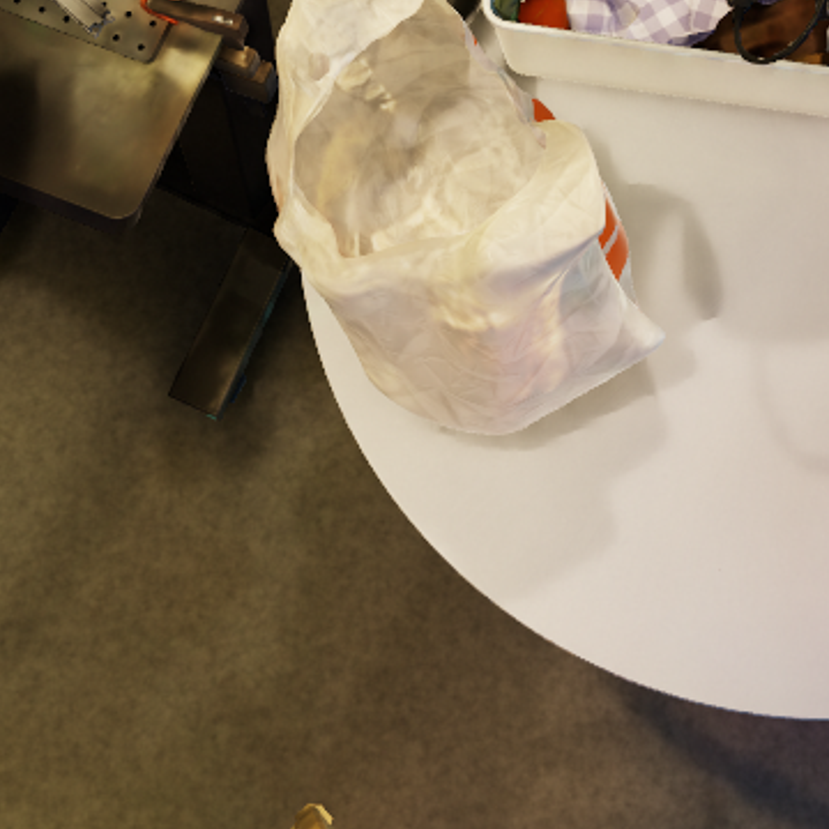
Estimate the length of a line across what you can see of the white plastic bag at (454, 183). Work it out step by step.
Actual size ≈ 24.8 cm
Opposite edges: (308, 281), (554, 118)
Apparent size = √((554 - 308)² + (281 - 118)²) = 295 px
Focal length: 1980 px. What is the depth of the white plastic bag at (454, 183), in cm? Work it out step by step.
Depth = focal length · actual size / apparent size = 1980 · 24.8 / 295 = 166.5 cm
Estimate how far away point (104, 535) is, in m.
2.50
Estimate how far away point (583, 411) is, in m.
1.82
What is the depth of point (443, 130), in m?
1.90
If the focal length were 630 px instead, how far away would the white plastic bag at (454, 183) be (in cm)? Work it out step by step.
Depth = focal length · actual size / apparent size = 630 · 24.8 / 295 = 53.0 cm
